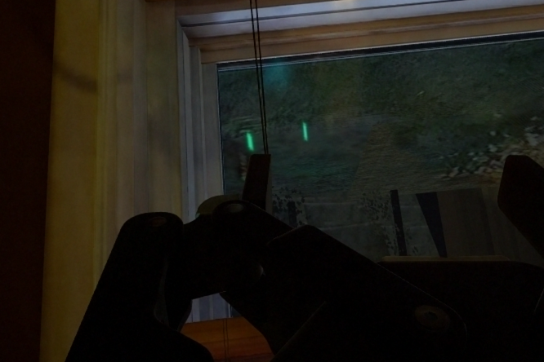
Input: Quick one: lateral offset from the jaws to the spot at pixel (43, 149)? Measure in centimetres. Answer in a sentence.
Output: To line the gripper up with the spot at pixel (43, 149), it needs to move 24.2 centimetres left.
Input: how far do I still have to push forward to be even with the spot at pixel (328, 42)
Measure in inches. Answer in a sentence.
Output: For the fingertips to be even with the spot at pixel (328, 42), the arm must advance 14.4 inches.
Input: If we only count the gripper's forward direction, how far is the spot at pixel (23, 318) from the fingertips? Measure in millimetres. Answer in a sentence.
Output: Projected onto the approach axis, the distance from the fingertips to the spot at pixel (23, 318) comes to 112 millimetres.
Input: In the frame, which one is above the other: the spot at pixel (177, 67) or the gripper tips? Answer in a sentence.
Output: The spot at pixel (177, 67) appears above the gripper tips in the frame.
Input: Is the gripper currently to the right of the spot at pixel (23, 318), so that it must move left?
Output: yes
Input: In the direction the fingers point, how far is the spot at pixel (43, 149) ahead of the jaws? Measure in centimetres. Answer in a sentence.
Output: The gripper's remaining advance to be level with the spot at pixel (43, 149) is 19.5 centimetres.
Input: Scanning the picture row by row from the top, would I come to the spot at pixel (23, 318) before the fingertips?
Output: No.
